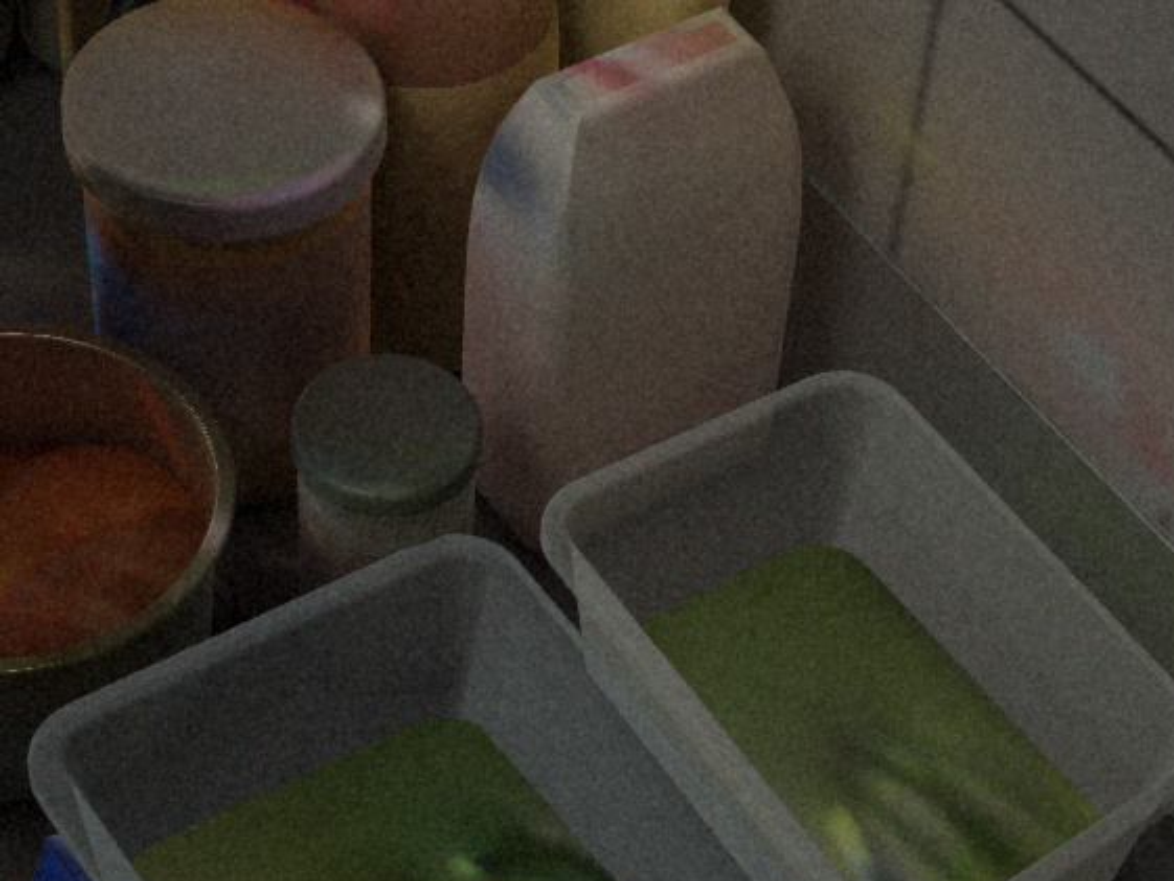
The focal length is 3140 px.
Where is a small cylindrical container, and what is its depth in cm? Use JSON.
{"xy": [384, 476], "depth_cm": 103.0}
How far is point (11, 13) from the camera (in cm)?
130.9
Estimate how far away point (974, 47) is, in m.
1.024
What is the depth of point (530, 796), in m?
1.063
